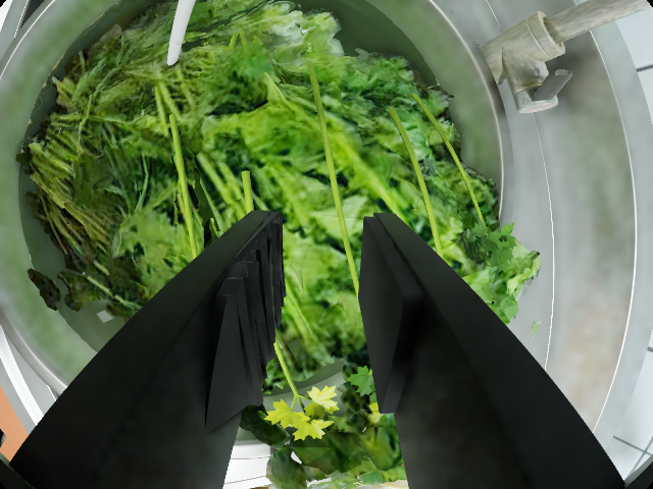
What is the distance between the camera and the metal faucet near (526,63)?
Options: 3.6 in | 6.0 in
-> 6.0 in
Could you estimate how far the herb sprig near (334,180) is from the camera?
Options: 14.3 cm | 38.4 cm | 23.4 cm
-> 14.3 cm
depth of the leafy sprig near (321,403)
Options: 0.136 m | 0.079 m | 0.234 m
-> 0.136 m
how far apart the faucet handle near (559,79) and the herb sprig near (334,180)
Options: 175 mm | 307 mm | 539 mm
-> 175 mm
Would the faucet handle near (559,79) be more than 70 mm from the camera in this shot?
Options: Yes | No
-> Yes
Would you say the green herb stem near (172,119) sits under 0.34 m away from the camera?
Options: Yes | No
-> Yes
